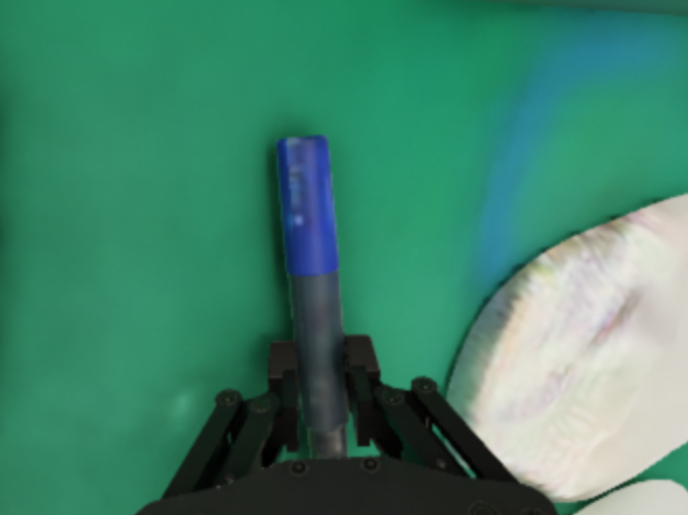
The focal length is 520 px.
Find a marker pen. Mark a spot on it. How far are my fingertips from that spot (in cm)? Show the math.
Where the fingertips would meet: pixel (319, 348), depth ≈ 17.4 cm
Marker pen: pixel (321, 403), depth ≈ 16.9 cm
Ahead = object depth − fingertip depth = 16.9 − 17.4 = -0.5 cm
Right of the fingertips ≈ 0.0 cm
Down from the fingertips ≈ 1.7 cm
Total distance = √(ahead² + right² + down²) = √((-0.5)² + 0.0² + 1.7²) = 1.8 cm
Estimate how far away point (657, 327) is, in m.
0.216
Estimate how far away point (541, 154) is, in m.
0.214
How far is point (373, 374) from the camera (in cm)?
15.2
